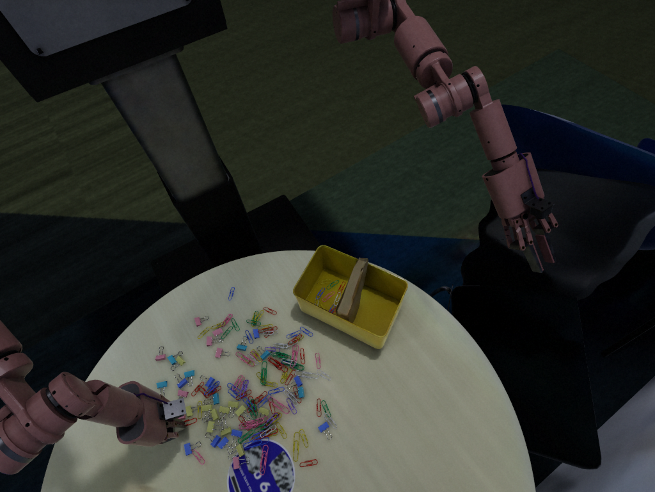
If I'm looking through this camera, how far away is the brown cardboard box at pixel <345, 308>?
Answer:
around 75.4 cm
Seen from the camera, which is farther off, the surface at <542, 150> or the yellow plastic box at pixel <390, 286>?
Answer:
the surface at <542, 150>
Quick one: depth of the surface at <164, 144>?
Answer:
around 72.7 cm
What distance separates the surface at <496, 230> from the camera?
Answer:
around 103.1 cm
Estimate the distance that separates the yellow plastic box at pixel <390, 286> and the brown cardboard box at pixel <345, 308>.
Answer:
around 13.8 cm
